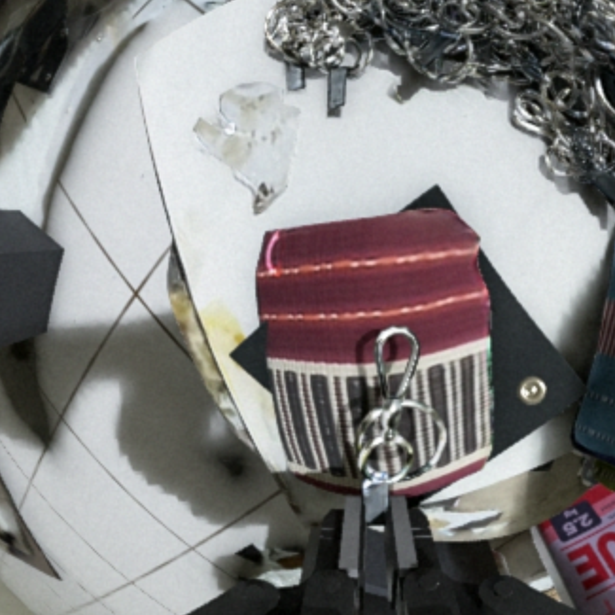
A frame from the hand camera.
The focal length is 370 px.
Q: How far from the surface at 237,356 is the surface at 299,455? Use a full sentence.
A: The distance of the surface at 299,455 from the surface at 237,356 is about 5.3 cm.
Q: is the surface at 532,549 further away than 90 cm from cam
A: No.
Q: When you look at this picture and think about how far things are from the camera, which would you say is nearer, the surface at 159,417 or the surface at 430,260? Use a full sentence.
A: Weighing the surface at 159,417 against the surface at 430,260 for camera distance, the nearer is the surface at 430,260.
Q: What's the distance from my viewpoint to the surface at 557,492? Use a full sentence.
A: The range from the camera to the surface at 557,492 is 16.4 cm.
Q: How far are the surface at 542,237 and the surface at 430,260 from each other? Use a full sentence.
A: The surface at 430,260 lies at a distance from the surface at 542,237 of about 6.2 cm.
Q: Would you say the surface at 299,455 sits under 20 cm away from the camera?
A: Yes.
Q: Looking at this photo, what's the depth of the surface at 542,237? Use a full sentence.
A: Looking through the camera, the surface at 542,237 is about 13.8 cm away.
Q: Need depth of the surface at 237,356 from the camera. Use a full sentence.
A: The surface at 237,356 appears at a camera distance of 16.0 cm.
